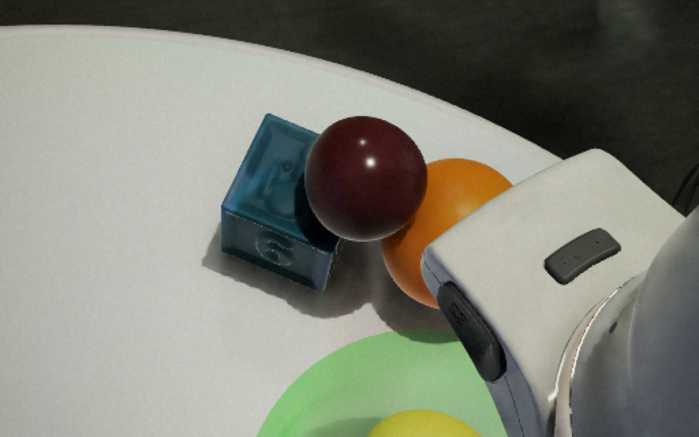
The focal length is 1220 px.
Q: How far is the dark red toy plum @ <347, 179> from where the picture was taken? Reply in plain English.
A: Somewhere near 51.3 cm.
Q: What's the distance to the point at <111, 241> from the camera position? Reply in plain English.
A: Looks like 59.3 cm.
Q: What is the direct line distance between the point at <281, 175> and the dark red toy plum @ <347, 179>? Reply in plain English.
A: About 5.6 cm, straight-line.
